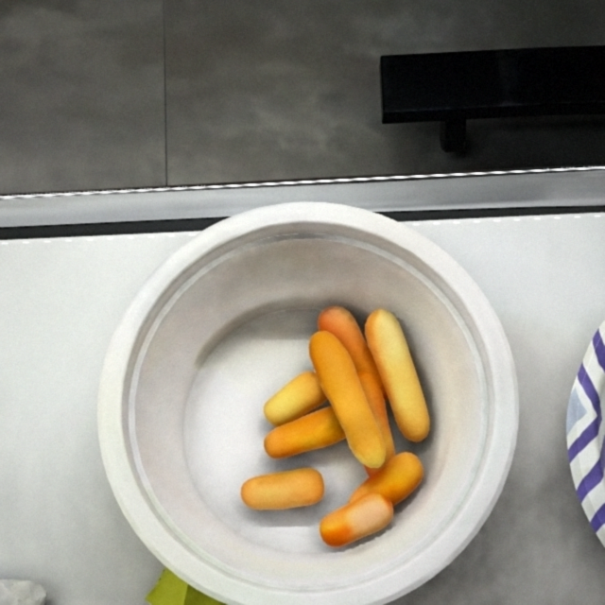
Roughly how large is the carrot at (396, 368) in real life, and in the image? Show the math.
Physical size ≈ 5.5 cm
Edge pixels: (375, 310), (422, 440)
Apparent size = √((422 − 375)² + (440 − 310)²) = 138 px
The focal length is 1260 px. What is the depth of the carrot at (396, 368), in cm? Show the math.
Depth = focal length × physical size / apparent size = 1260 × 5.5 / 138 = 50.2 cm
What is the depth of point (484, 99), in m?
1.363
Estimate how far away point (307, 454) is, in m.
0.514
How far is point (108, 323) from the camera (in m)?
0.532
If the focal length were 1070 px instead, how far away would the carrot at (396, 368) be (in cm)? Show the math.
Depth = focal length × physical size / apparent size = 1070 × 5.5 / 138 = 42.6 cm
